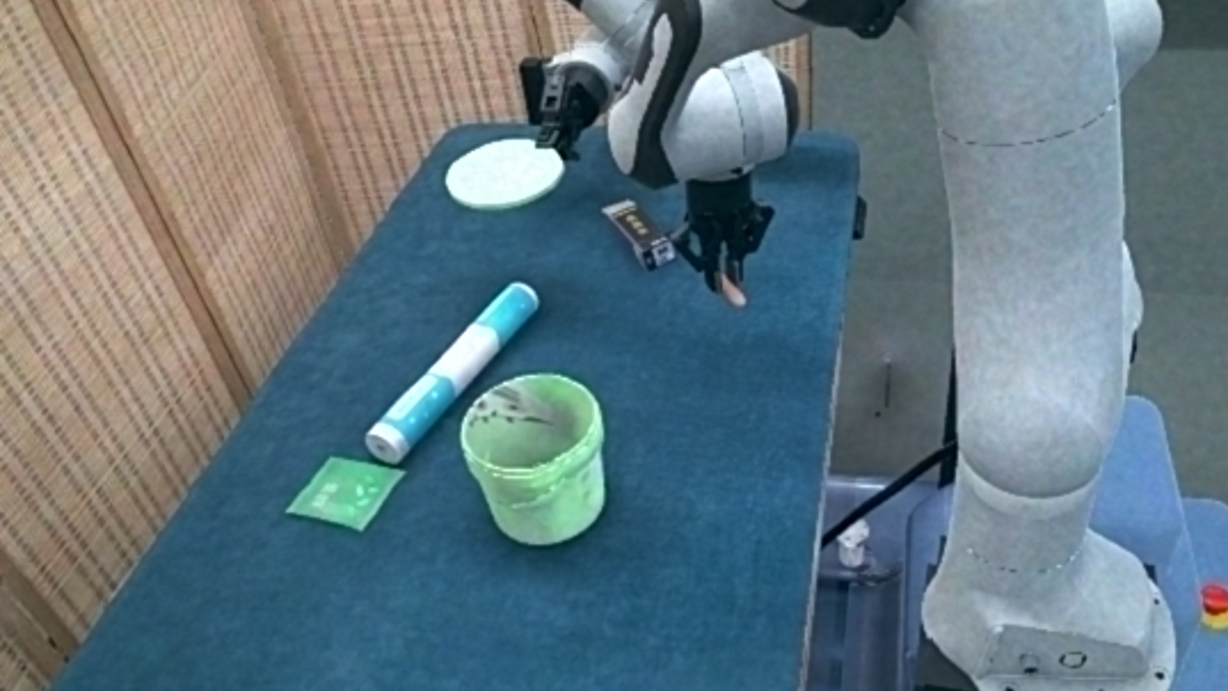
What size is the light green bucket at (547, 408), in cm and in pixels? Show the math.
Physical span ~ 17.7 cm
Edge pixels: (532, 375), (532, 544)
Span in pixels = 544 - 375 = 169 px
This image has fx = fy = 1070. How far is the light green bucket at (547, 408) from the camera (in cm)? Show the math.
Distance from the camera = focal length * physical span / span in pixels = 1070 * 17.7 / 169 = 112.1 cm
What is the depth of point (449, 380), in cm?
126.4
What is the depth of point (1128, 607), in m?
0.904
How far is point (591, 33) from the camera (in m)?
1.528
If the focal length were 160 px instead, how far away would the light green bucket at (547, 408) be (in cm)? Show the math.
Distance from the camera = focal length * physical span / span in pixels = 160 * 17.7 / 169 = 16.8 cm
